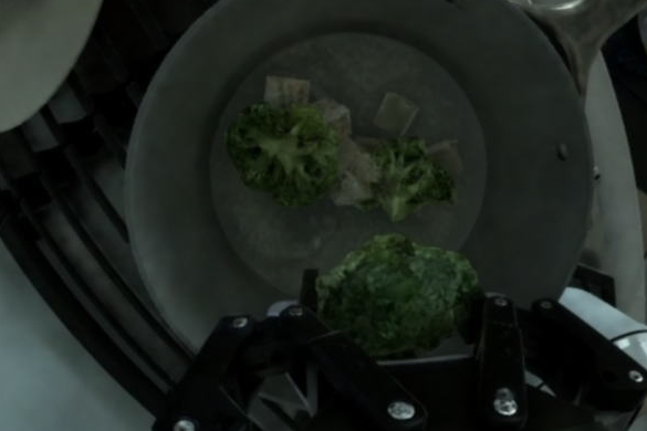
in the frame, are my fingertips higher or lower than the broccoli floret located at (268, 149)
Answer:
In the frame, the fingertips appear lower than the broccoli floret located at (268, 149).
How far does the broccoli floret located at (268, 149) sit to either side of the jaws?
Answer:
Should be 6 cm left.
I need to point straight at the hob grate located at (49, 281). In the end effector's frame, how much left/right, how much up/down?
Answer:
Go 27 cm left and 4 cm down.
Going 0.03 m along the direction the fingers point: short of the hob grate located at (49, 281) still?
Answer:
yes
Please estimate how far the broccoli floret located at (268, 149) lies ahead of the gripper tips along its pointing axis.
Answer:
Around 3 cm forward.
